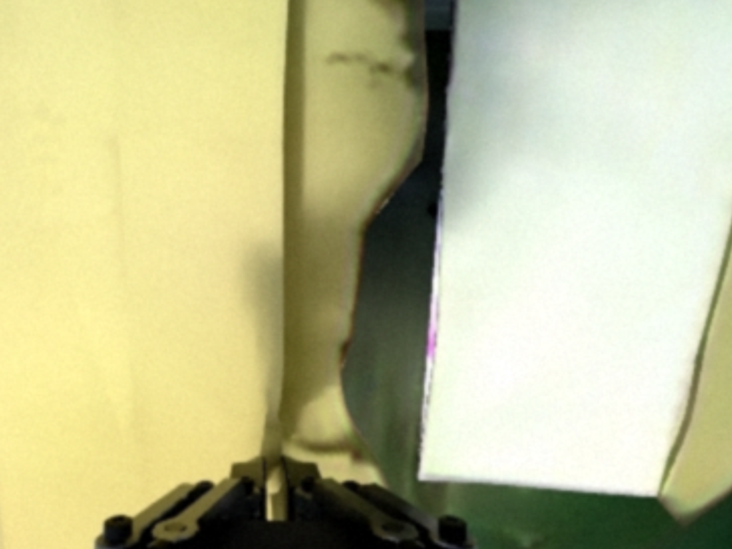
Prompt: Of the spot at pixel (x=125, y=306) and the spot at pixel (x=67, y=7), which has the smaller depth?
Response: the spot at pixel (x=67, y=7)

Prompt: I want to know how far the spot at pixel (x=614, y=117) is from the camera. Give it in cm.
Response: 30.5 centimeters

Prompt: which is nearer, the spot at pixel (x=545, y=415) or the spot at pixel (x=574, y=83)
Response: the spot at pixel (x=574, y=83)

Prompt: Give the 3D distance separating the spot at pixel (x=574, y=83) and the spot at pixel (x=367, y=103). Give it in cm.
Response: 14.4 centimeters

